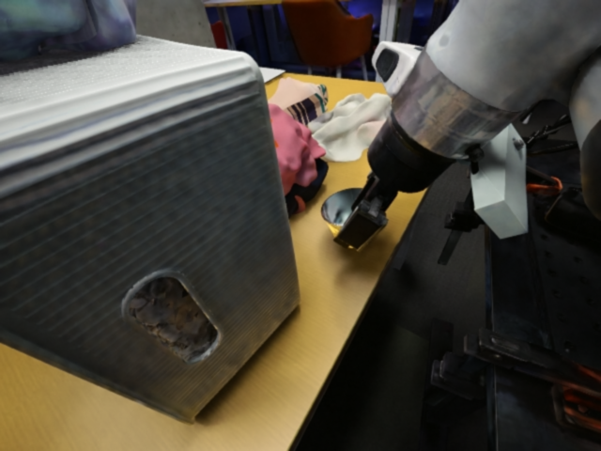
The white basket seen at (108, 130) sits 0.106 meters from the camera.
When the point at (304, 262) and the point at (34, 111) are compared by distance to the camera, the closer is the point at (34, 111).
A string stretched from the point at (34, 111) to the white basket seen at (108, 130) would measure 0.022 meters.
The real-world distance between the point at (52, 400) and the point at (458, 328) is approximately 1.128 meters.
From where the picture was taken, the point at (69, 306) is about 0.121 meters away.
In this image, the depth of the point at (458, 328) is roughly 0.988 meters.
In this photo, of the point at (149, 80) and the point at (52, 400), the more distant one is the point at (52, 400).
The estimated depth of the point at (275, 389) from the camera is 0.276 meters.
